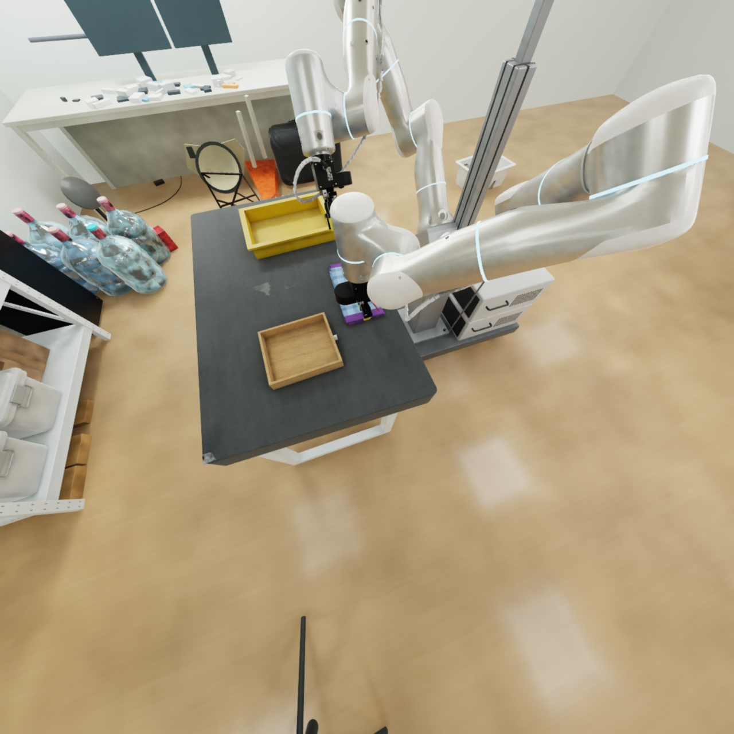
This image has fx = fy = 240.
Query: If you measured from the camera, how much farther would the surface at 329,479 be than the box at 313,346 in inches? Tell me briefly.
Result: Around 20.0 inches, I think.
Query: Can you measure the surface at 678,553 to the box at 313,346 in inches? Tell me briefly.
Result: That's roughly 79.3 inches.
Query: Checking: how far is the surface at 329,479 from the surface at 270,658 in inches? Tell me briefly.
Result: It comes to 28.6 inches.
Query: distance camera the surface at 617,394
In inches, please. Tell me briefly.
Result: About 60.6 inches.
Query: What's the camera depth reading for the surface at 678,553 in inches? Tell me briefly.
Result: Approximately 46.3 inches.
